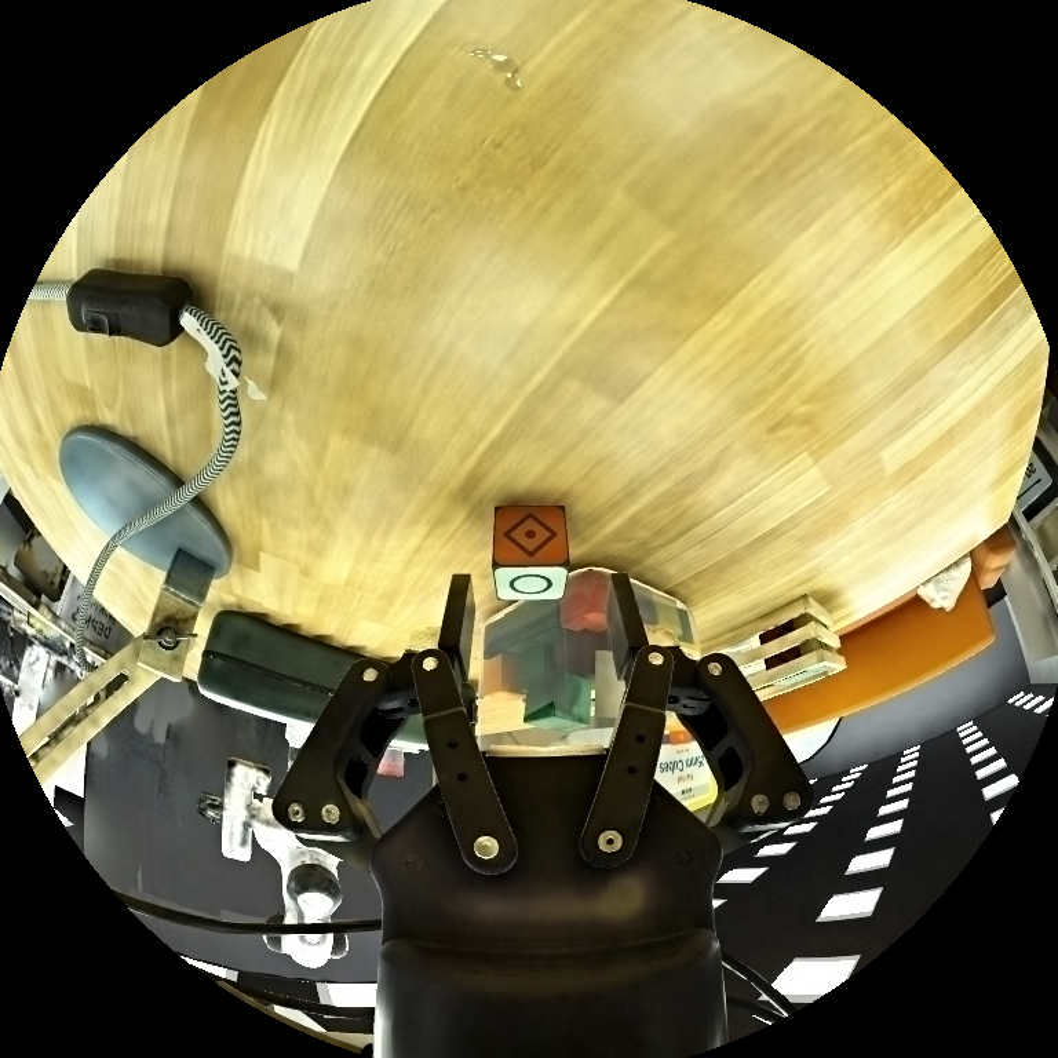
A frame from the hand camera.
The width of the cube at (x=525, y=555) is 3 centimetres.
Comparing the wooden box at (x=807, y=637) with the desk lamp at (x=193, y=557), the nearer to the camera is the desk lamp.
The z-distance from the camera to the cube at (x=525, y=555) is 14 centimetres.
